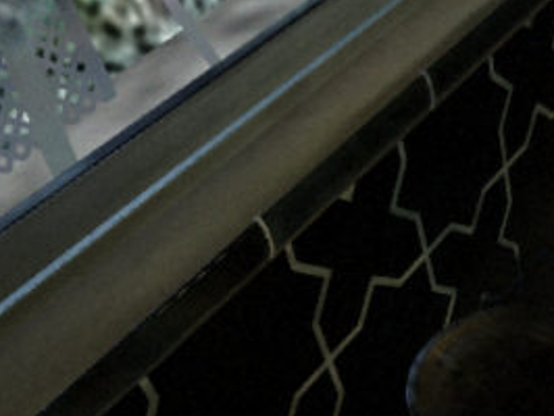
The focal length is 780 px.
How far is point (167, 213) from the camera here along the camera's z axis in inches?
17.26

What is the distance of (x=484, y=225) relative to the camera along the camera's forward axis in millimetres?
577

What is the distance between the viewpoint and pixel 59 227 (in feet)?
1.325

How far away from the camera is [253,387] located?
0.428 meters

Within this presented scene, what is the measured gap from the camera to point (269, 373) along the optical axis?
1.431ft

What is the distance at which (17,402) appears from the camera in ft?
1.133

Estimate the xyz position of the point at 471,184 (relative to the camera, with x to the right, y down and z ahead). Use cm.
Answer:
(13.9, -1.7, 55.1)

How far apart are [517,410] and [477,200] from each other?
0.565 ft

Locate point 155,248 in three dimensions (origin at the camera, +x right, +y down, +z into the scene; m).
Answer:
(-0.062, 0.022, 0.413)

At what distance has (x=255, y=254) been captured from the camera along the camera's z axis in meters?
0.404

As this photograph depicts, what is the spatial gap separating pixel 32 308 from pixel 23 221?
4.3 cm

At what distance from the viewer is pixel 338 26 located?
20.52 inches

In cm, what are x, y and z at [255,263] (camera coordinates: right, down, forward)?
(-1.1, 2.9, 40.6)

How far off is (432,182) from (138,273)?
8.38 inches

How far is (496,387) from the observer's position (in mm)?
463
